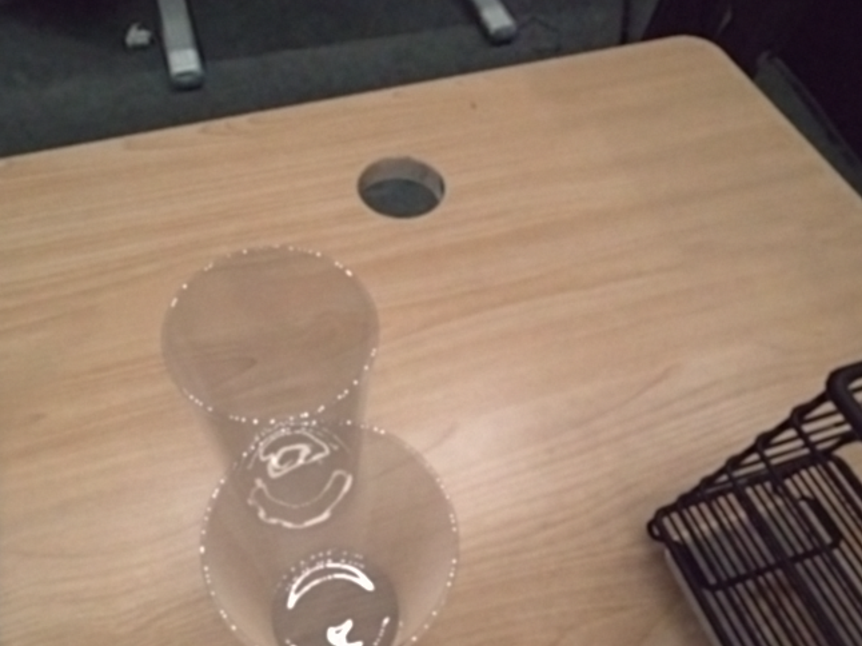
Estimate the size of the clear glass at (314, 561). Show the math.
Real size ≈ 6.2 cm
Opposite edges: (241, 641), (417, 452)
Size in pixels = √((417 − 241)² + (641 − 452)²) = 258 px
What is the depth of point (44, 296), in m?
0.322
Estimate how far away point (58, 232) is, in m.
0.344
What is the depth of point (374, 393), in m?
0.298
